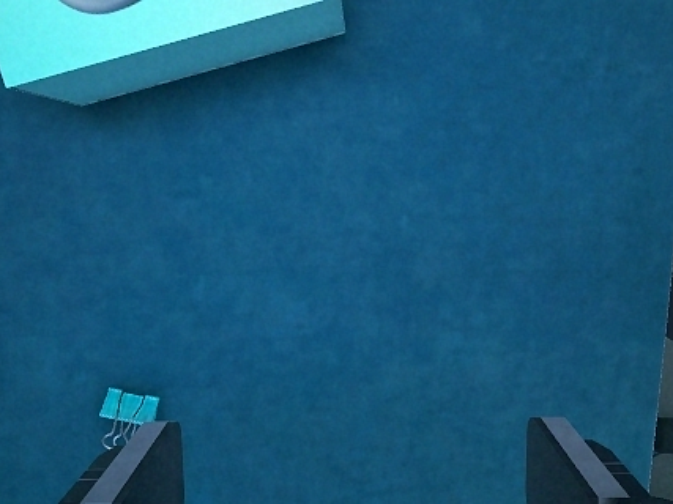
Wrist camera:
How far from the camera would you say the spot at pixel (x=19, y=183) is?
About 42.1 centimetres.
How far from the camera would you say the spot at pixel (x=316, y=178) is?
About 42.1 centimetres.
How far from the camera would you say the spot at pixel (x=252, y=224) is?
About 42.4 centimetres.
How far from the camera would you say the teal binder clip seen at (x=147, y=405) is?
About 43.2 centimetres.
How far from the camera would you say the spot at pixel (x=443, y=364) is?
About 43.5 centimetres.
